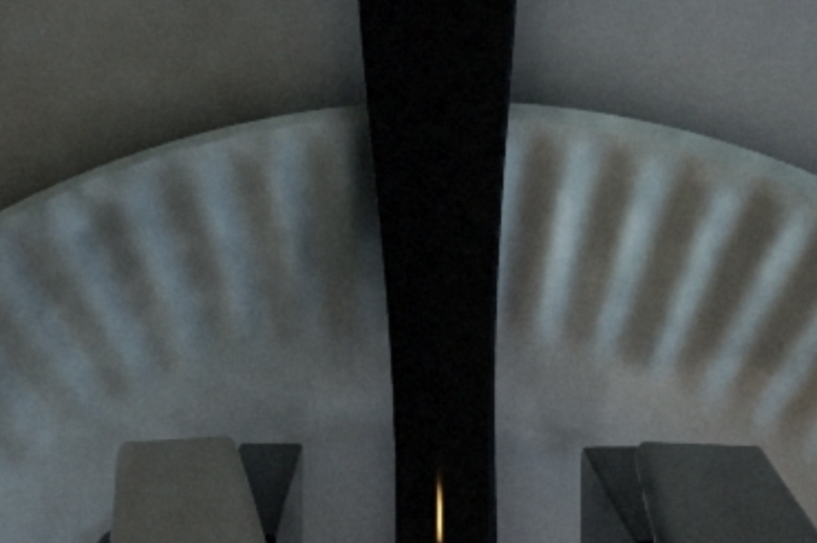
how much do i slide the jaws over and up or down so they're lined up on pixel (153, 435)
To point right at pixel (153, 435), I need to shift 3.6 cm left and 0.5 cm up.

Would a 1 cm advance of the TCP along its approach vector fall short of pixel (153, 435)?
Yes

